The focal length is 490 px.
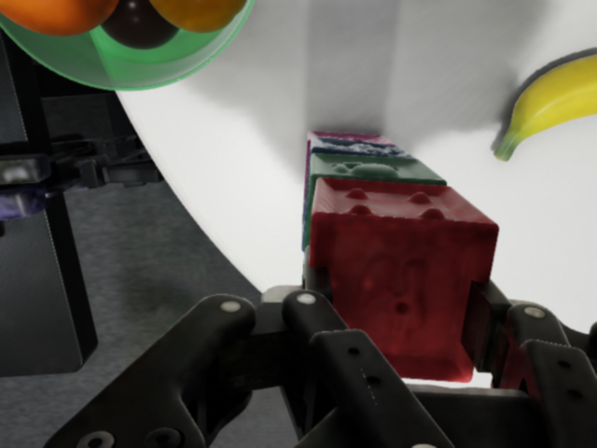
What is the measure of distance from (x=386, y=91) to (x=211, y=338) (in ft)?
0.892

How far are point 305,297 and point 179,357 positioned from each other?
0.037 m

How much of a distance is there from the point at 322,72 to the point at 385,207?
0.195 m

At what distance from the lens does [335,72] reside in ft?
1.088

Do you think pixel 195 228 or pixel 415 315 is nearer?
pixel 415 315

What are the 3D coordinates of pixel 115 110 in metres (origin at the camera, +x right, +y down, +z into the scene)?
(-0.502, -0.310, 1.333)

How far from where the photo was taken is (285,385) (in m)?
0.123

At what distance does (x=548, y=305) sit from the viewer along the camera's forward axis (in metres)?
0.379

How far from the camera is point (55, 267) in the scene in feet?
1.494

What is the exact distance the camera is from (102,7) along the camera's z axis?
0.242 m

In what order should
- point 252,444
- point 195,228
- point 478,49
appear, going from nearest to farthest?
point 478,49 < point 195,228 < point 252,444

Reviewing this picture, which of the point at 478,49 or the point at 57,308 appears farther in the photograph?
the point at 57,308

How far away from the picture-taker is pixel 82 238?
1509 mm

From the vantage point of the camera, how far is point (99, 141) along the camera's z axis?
1.688 ft

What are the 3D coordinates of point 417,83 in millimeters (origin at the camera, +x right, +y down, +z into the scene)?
(81, -96, 333)

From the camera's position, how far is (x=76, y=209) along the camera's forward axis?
1.482 m

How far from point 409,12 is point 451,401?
290mm

